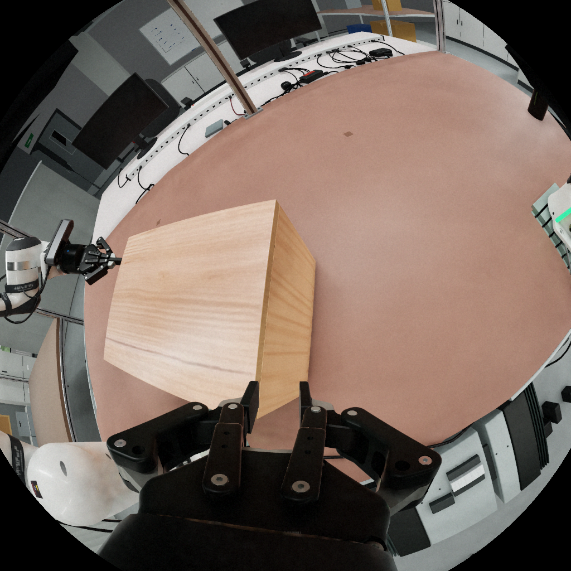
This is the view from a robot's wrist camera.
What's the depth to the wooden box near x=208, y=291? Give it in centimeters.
~26.5 cm
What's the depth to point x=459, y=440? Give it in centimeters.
~48.3 cm
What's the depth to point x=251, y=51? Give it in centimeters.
~81.5 cm
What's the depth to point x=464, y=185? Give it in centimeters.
~37.2 cm
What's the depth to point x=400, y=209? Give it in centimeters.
~41.8 cm
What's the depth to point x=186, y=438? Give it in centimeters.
~9.6 cm
